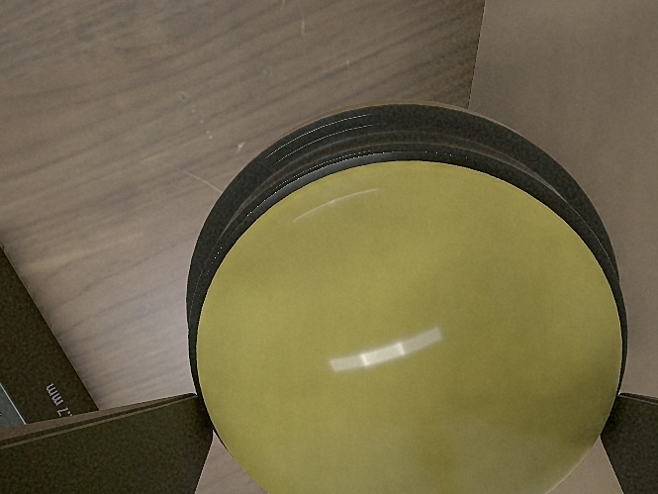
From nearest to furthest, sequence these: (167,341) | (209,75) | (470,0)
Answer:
(470,0)
(209,75)
(167,341)

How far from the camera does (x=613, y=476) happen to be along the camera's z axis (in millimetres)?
132

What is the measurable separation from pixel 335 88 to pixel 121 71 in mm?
109

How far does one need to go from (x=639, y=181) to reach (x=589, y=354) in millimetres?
72

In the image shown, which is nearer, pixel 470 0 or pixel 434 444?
pixel 434 444

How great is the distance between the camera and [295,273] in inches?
2.96

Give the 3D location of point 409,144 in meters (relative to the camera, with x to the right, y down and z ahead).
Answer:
(0.013, -0.016, 0.078)

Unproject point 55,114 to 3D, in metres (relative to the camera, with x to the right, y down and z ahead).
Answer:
(-0.138, -0.068, 0.277)

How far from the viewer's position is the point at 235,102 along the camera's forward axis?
0.264m

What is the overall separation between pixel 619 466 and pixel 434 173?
62mm

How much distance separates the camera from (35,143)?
0.281 m

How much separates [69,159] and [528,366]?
0.271 meters

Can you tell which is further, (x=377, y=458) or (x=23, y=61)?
(x=23, y=61)

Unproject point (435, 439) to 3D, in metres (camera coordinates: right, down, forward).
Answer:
(0.016, 0.028, 0.073)

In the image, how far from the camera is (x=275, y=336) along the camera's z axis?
0.076 meters

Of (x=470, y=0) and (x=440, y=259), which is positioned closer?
(x=440, y=259)

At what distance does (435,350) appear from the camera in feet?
0.230

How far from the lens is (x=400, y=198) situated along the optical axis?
73mm

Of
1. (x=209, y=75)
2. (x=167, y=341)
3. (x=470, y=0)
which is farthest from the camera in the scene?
(x=167, y=341)

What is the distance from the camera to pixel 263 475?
8.9cm

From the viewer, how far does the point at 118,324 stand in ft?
0.948

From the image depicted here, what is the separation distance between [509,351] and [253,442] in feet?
0.143
